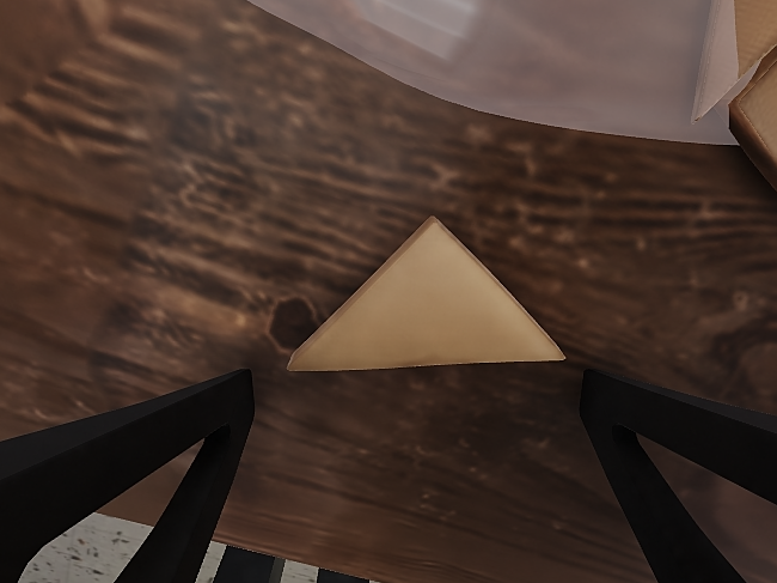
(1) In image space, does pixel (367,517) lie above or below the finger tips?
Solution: below
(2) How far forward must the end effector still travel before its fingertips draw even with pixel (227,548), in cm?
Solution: 20cm
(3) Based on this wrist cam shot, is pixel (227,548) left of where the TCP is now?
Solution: yep
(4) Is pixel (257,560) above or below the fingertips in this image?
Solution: below
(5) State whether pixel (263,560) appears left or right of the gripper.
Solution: left
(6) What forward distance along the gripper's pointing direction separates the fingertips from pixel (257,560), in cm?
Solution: 19cm
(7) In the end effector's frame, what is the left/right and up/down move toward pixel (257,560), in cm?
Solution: 14cm left / 32cm down
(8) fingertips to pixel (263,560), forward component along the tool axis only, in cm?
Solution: 19cm
